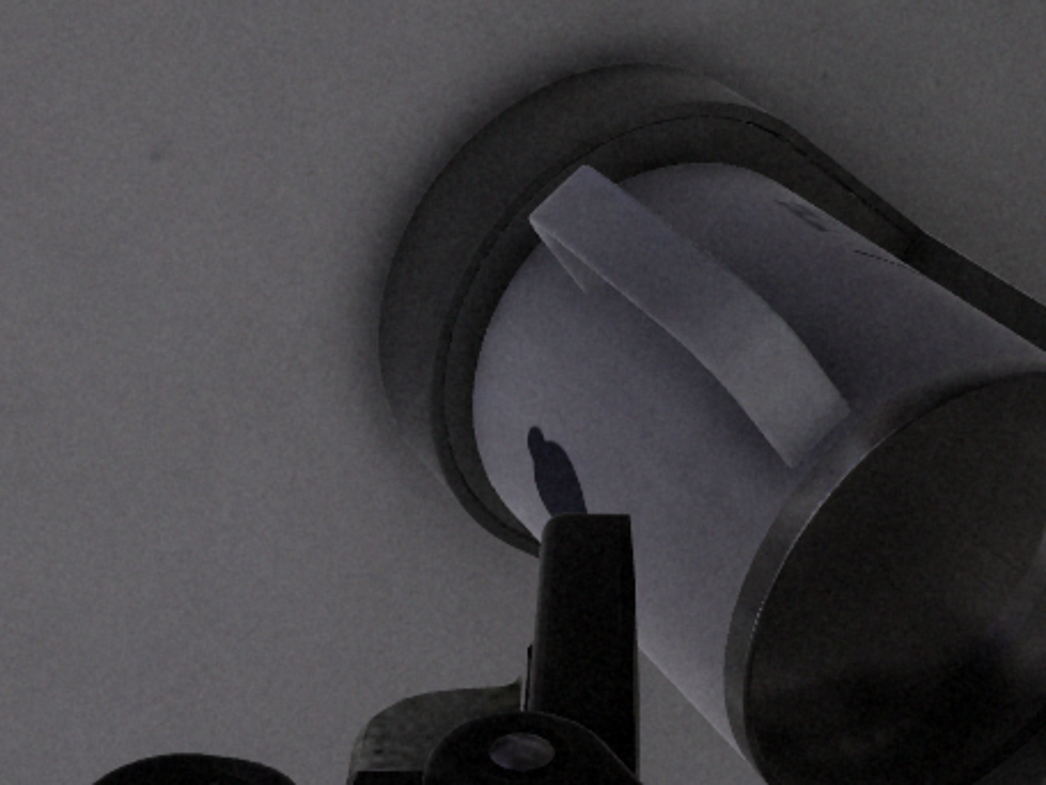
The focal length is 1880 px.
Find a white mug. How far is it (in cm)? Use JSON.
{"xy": [893, 503], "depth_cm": 38.8}
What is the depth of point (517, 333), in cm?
35.9
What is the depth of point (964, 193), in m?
0.475
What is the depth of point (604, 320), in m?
0.343
